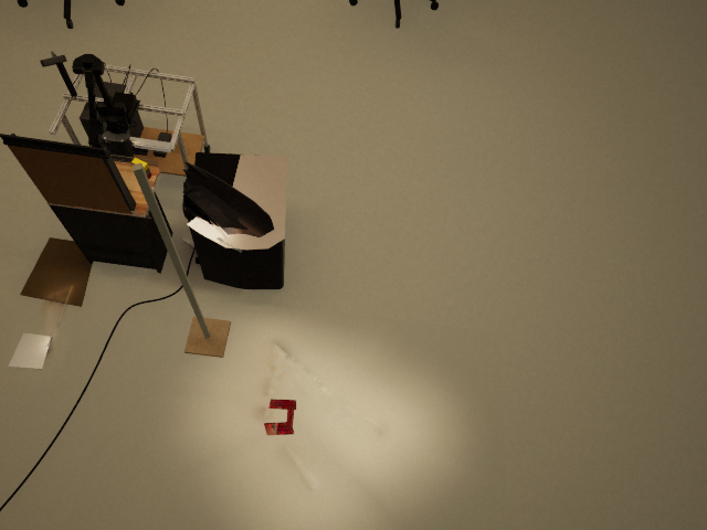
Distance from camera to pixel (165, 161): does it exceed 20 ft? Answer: no
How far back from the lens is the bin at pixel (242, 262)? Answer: 7.9 ft
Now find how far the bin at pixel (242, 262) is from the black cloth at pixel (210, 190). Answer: 1.2 ft
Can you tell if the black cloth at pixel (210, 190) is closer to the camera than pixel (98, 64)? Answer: no
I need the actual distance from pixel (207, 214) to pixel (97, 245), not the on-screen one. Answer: 2.0 ft
